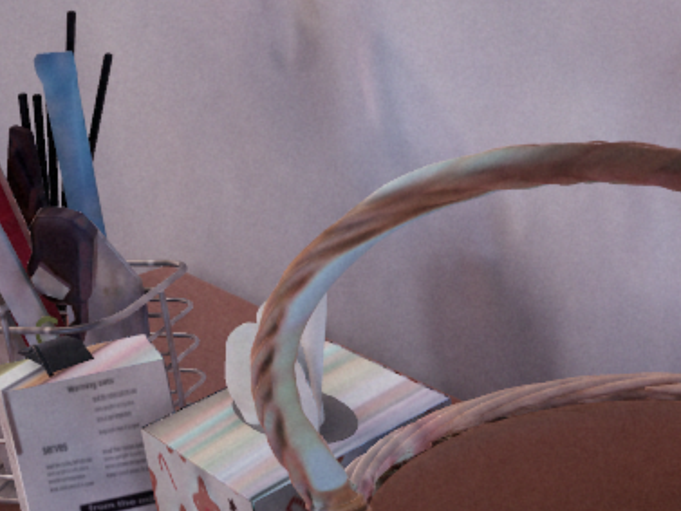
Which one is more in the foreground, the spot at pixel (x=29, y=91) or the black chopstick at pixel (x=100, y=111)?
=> black chopstick at pixel (x=100, y=111)
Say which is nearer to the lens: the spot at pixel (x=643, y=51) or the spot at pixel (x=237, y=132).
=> spot at pixel (x=643, y=51)
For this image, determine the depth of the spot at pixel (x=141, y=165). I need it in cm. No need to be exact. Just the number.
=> 134
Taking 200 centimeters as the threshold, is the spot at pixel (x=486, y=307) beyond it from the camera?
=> nope
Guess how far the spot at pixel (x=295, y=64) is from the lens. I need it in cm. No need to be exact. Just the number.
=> 108
